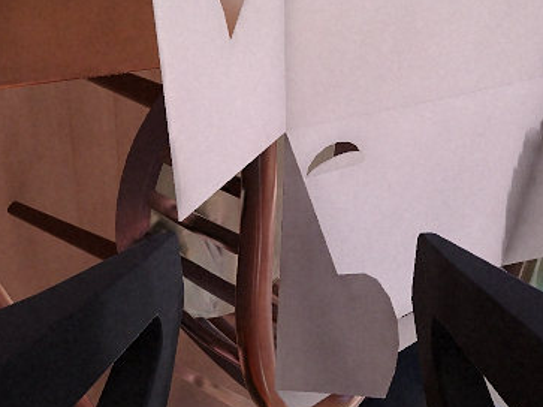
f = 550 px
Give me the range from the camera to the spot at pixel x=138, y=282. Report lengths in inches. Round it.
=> ~3 in
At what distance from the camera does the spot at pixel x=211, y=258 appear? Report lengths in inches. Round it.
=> ~39 in
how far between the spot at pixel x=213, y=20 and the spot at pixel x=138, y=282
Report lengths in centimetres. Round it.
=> ~7 cm
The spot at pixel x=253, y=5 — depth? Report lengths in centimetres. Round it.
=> ~14 cm
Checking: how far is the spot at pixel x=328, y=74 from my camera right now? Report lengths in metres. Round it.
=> ~0.17 m
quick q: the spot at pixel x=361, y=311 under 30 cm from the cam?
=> yes
